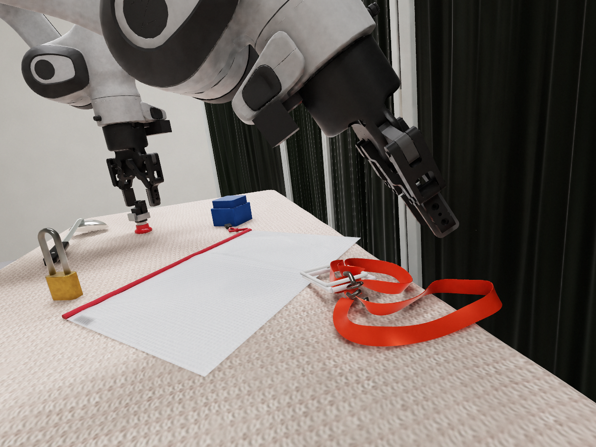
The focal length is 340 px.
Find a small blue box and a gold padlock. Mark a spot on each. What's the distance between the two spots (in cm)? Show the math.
Small blue box: at (222, 206), depth ≈ 67.6 cm
Gold padlock: at (59, 289), depth ≈ 41.0 cm
Offset across the image ≈ 17.8 cm
Depth offset = 67.6 - 41.0 = 26.6 cm
Straight-line distance = sqrt(offset across the image^2 + depth offset^2) = sqrt(17.8^2 + 26.6^2) = 32.0 cm
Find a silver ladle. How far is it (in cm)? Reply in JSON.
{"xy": [91, 224], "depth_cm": 74.9}
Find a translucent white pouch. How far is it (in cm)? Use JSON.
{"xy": [226, 285], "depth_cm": 38.9}
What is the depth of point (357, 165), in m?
0.83
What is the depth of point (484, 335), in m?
0.26
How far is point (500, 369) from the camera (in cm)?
22.1
